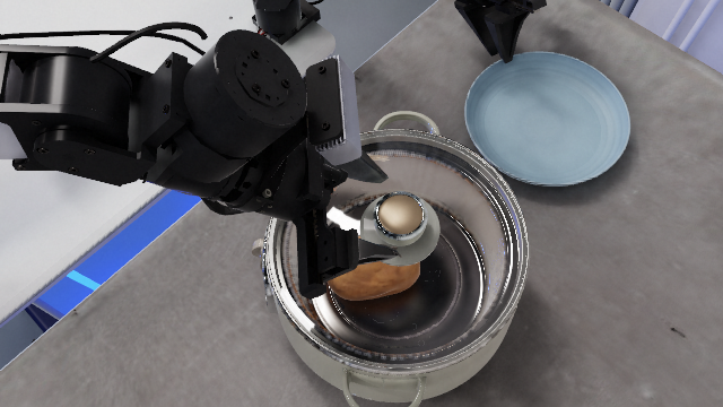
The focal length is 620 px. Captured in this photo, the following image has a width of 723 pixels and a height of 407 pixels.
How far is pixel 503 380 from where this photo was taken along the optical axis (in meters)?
0.64

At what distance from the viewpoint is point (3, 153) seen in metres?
0.35

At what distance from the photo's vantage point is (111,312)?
681mm

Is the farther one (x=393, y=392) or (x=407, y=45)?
(x=407, y=45)

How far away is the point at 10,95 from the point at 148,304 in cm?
39.6

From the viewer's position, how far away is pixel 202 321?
673 mm

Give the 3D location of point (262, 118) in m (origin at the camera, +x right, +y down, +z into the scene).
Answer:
(-0.052, -0.045, 0.329)

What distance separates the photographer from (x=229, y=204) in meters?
0.41

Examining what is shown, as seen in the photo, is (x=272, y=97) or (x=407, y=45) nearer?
(x=272, y=97)

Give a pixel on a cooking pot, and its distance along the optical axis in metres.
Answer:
(349,378), 0.536 metres

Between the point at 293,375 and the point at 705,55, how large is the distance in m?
1.43

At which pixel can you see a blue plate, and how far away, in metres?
[556,139], 0.760 metres

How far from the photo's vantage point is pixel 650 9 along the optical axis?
1.60m

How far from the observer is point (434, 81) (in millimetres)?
812

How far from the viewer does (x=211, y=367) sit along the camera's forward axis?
0.65 m

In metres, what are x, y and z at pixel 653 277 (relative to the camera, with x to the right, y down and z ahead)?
(0.320, 0.081, 0.680)

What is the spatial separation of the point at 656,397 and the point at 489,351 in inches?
7.93

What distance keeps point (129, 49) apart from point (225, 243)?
32.3 centimetres

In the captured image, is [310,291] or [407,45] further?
[407,45]
